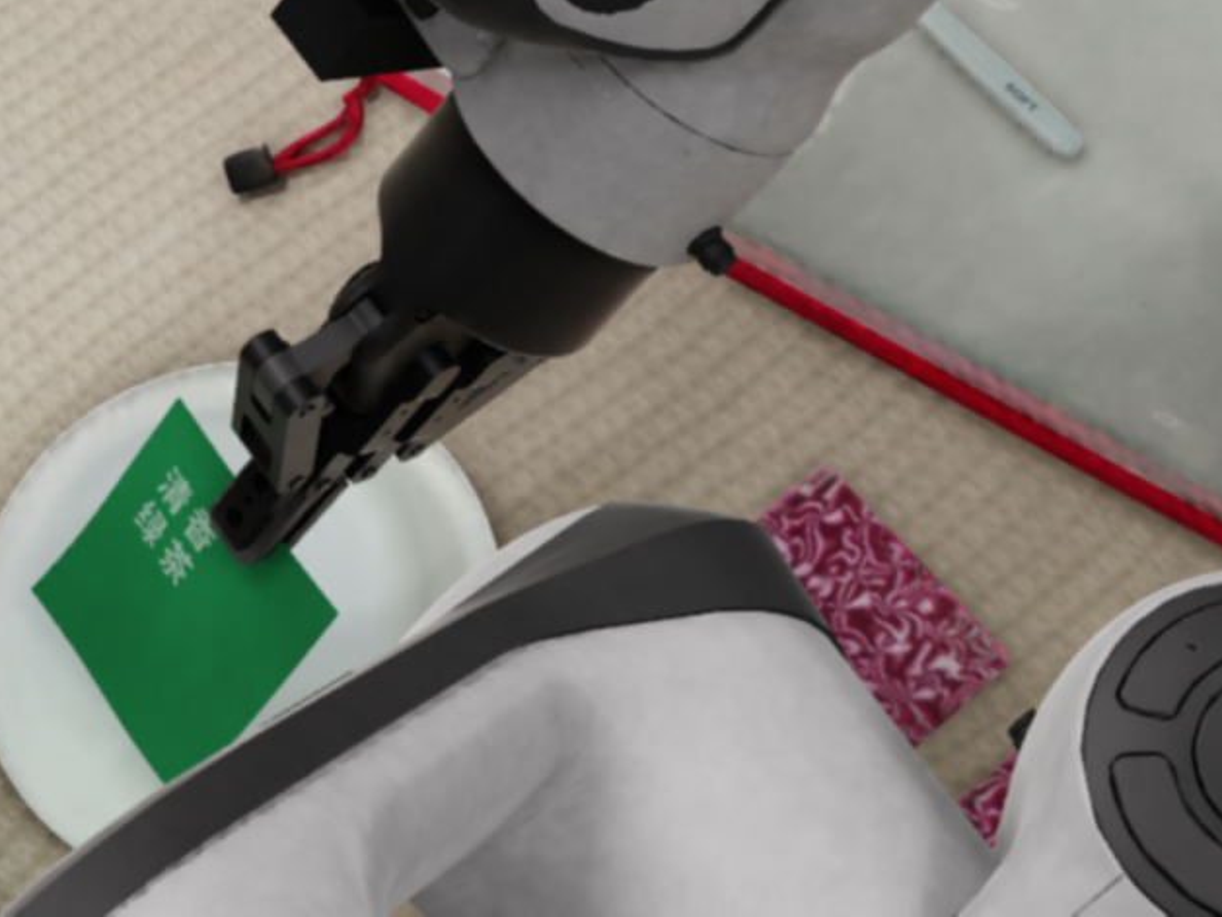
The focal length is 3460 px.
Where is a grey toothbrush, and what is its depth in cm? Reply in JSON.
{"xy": [1059, 135], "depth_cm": 111.8}
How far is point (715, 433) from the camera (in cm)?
111.1
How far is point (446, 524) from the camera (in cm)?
110.4
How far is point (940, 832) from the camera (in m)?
0.65
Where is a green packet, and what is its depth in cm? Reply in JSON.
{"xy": [158, 590], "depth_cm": 106.2}
